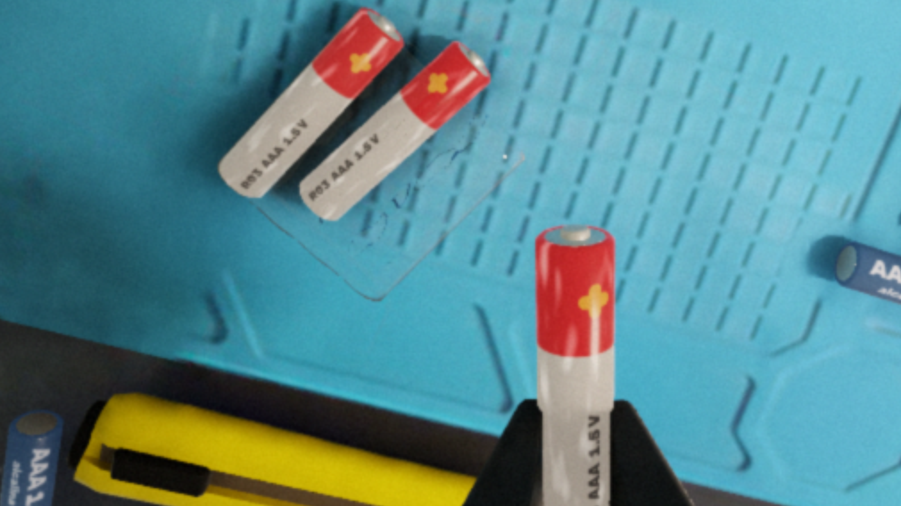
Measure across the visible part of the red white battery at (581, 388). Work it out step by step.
Real size ≈ 1.0 cm
Endpoints: (537, 388), (613, 388)
Size in pixels = 613 - 537 = 76 px
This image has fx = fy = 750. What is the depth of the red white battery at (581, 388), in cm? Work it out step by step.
Distance from the camera = focal length × real size / size in pixels = 750 × 1.0 / 76 = 9.9 cm
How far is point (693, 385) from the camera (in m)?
0.17
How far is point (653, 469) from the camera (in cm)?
8.4
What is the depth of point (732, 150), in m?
0.16
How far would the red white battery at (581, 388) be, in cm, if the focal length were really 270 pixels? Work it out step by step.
Distance from the camera = focal length × real size / size in pixels = 270 × 1.0 / 76 = 3.6 cm
